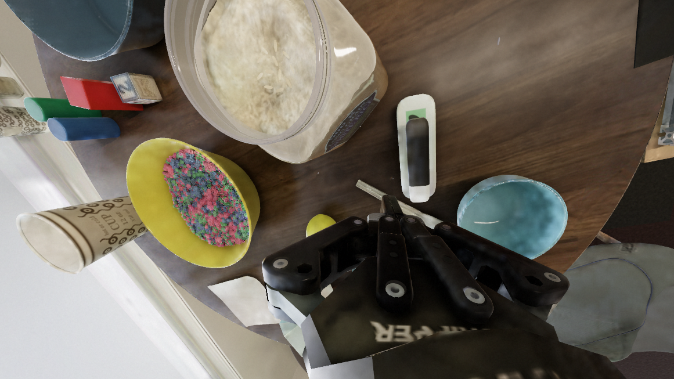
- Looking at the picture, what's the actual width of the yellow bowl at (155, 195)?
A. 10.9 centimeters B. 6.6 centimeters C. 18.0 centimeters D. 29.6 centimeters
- C
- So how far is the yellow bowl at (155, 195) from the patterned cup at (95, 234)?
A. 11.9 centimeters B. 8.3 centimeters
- B
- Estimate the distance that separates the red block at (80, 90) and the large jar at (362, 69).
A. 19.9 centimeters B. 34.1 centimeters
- B
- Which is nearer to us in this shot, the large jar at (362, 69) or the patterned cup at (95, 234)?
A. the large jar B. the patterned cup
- A
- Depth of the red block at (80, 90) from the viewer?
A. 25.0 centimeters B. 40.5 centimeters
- A
